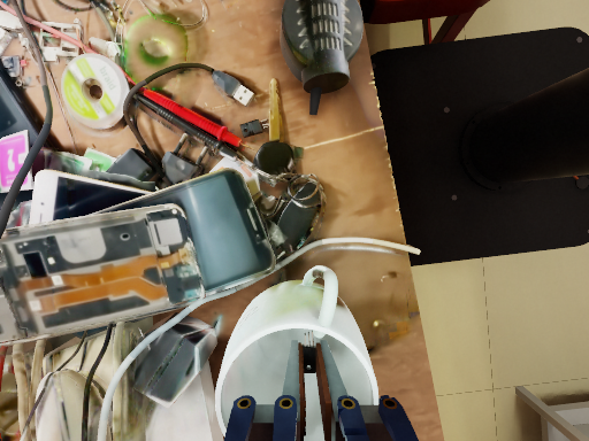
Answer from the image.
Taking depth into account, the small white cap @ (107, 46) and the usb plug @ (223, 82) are nine centimetres apart.
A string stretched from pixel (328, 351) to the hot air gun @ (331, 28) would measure twenty-one centimetres.
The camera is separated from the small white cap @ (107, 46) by nineteen centimetres.
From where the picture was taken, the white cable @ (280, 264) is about twenty-one centimetres away.
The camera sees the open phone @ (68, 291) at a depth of eighteen centimetres.
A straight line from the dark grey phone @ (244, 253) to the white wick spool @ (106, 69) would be eighteen centimetres long.
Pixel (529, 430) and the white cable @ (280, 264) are one hundred forty-six centimetres apart.
